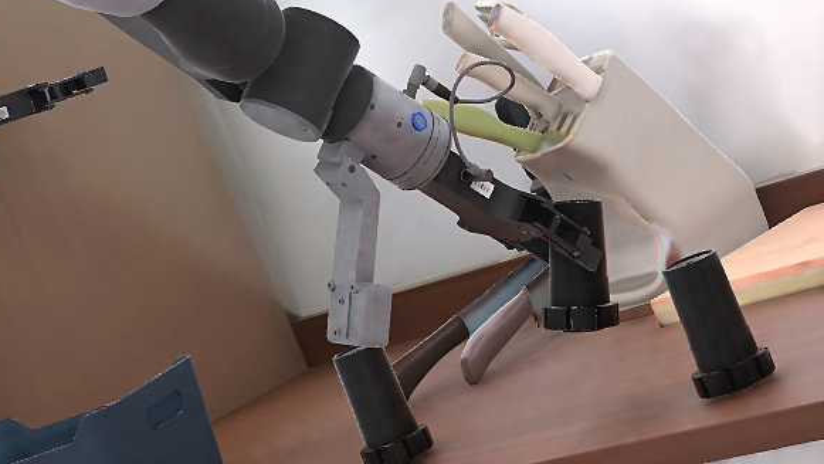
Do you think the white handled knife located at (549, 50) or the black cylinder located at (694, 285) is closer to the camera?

the black cylinder

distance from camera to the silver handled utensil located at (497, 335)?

7.9 feet

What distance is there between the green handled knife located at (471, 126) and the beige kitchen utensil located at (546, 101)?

0.3 feet

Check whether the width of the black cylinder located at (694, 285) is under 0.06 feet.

no

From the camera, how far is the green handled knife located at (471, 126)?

7.6 feet

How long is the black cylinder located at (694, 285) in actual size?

0.3 feet

